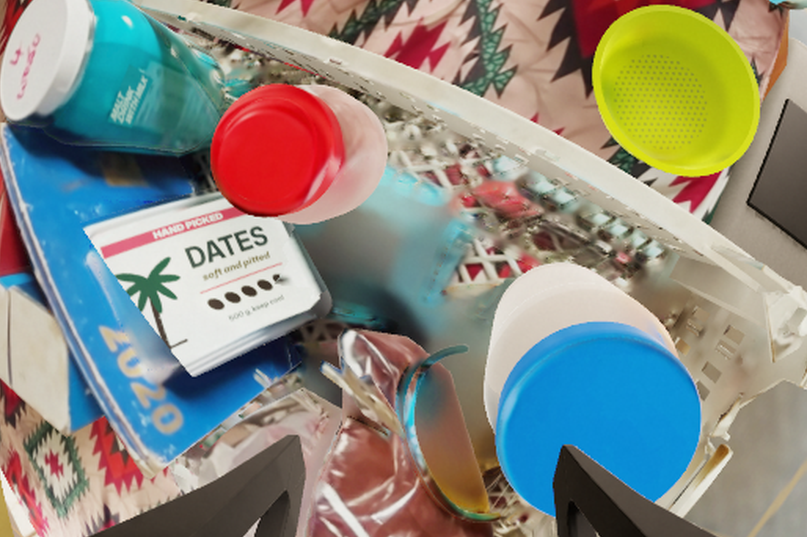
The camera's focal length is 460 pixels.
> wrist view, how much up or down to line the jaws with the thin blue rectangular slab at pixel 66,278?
Target offset 2.4 centimeters up.
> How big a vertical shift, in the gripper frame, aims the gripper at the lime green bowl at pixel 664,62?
Move 13.4 centimeters up.
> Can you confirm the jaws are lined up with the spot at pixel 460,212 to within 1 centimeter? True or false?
False
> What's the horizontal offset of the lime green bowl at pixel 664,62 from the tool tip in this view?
About 16.0 centimeters to the right, I think.
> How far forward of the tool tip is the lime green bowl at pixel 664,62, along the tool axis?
23.3 centimeters.
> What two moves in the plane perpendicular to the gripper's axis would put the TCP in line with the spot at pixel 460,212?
You'd move 1.5 centimeters to the right and 1.4 centimeters up.
